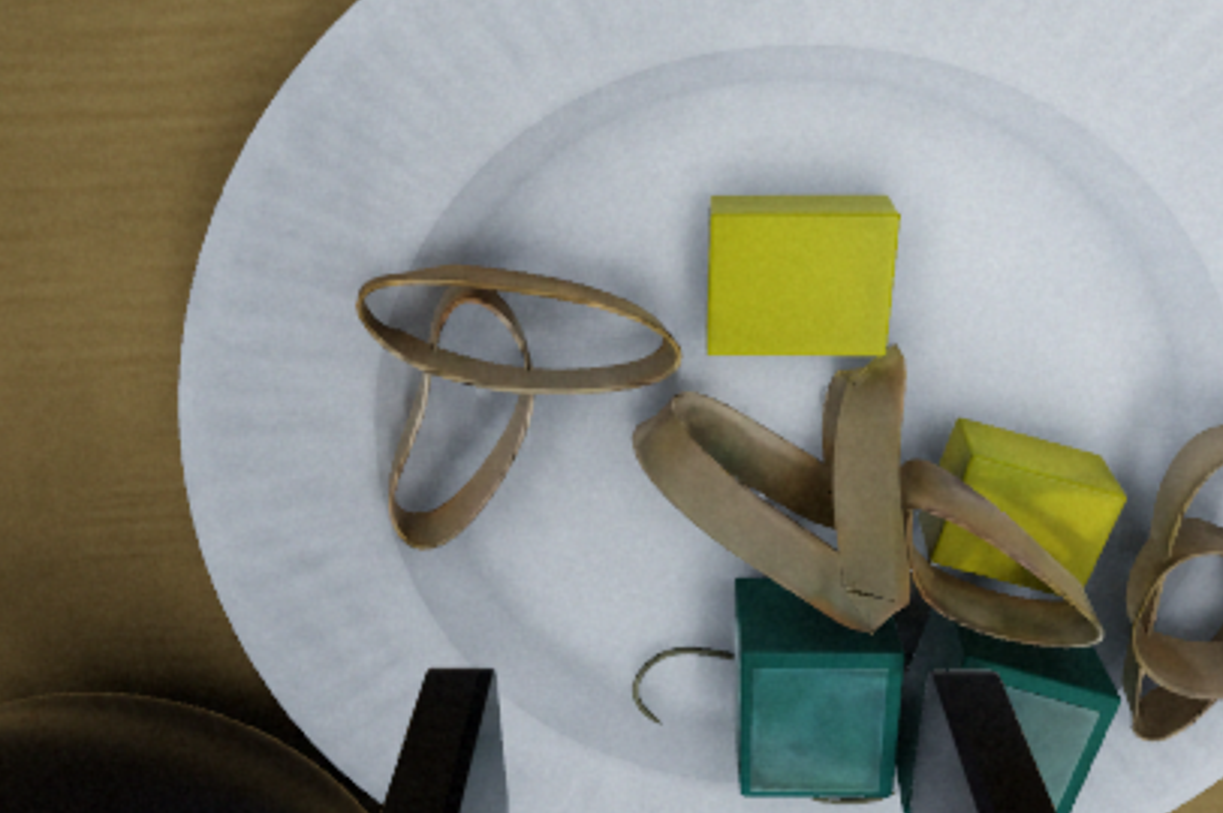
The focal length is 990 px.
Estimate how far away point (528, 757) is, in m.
0.211
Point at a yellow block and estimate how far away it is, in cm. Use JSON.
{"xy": [787, 296], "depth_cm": 17.2}
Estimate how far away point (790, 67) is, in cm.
16.4
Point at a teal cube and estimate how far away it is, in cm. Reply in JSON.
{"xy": [829, 675], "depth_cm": 19.0}
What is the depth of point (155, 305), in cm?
19.1
